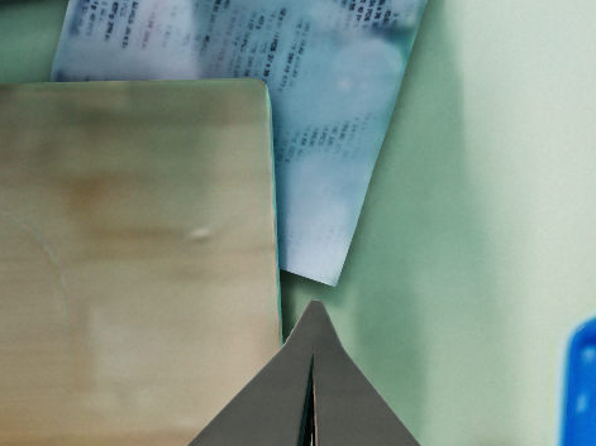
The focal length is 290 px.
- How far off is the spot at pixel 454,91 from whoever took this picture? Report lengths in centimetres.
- roughly 13.6 centimetres
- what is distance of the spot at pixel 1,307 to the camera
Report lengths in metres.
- roughly 0.117 metres
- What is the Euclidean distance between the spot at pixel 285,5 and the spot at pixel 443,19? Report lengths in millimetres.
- roughly 72 millimetres
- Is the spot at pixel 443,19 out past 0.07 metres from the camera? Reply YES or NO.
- YES
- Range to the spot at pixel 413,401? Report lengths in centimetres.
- roughly 13.1 centimetres
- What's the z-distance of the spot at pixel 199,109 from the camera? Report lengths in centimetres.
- roughly 11.9 centimetres
